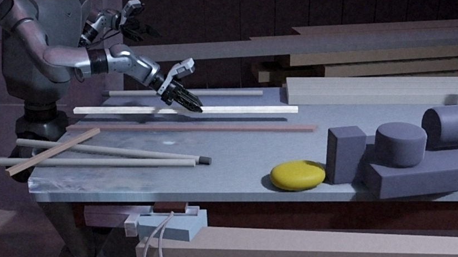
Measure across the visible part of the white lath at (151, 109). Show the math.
Physical size ≈ 55.9 cm
Edge pixels: (73, 110), (297, 109)
Apparent size = √((297 - 73)² + (110 - 109)²) = 224 px
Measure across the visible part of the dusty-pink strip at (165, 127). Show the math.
Physical size ≈ 61.4 cm
Edge pixels: (65, 127), (317, 127)
Apparent size = 317 - 65 = 252 px
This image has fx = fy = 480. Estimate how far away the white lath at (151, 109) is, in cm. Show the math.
Depth = focal length · physical size / apparent size = 480 · 55.9 / 224 = 119.8 cm
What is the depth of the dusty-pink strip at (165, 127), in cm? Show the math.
Depth = focal length · physical size / apparent size = 480 · 61.4 / 252 = 117.0 cm
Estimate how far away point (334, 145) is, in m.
0.885
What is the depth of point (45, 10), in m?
1.177
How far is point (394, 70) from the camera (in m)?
2.037
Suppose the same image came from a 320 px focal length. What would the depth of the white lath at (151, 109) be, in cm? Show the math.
Depth = focal length · physical size / apparent size = 320 · 55.9 / 224 = 79.9 cm
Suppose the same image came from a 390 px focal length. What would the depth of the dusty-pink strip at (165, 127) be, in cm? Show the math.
Depth = focal length · physical size / apparent size = 390 · 61.4 / 252 = 95.0 cm
